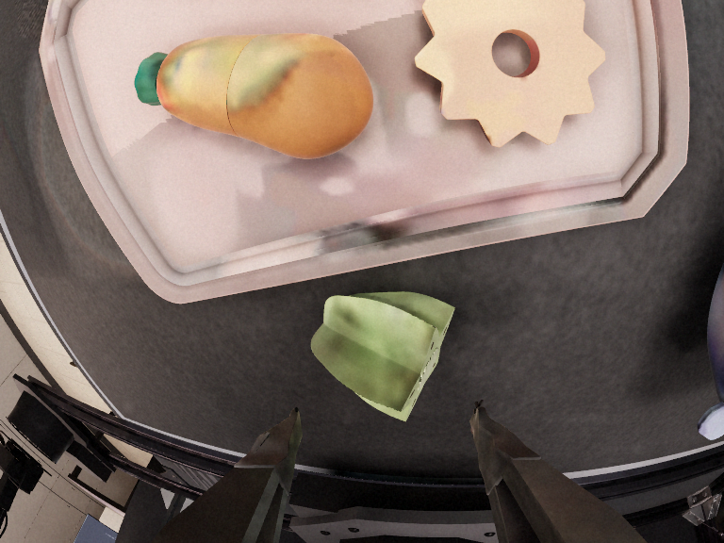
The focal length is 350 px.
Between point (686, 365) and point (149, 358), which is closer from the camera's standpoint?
point (686, 365)

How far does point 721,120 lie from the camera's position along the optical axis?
6.8 centimetres

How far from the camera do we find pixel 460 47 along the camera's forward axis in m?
0.073

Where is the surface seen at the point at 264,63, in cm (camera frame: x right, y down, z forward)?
(-2.1, -4.5, 6.5)

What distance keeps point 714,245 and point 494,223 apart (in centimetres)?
11.2

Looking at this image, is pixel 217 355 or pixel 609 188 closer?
pixel 609 188

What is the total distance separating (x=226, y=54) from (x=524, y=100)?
0.249 feet

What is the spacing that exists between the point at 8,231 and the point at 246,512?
10.95 inches

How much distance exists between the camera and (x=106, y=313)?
184mm

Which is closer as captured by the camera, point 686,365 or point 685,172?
point 685,172

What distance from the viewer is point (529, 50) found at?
0.249 feet

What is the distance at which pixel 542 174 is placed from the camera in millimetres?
96

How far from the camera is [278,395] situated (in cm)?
19.0

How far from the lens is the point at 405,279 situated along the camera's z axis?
13.1cm

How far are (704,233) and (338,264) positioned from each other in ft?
0.498

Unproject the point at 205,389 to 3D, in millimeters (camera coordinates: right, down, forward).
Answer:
(-104, 79, 205)

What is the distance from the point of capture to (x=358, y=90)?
71mm
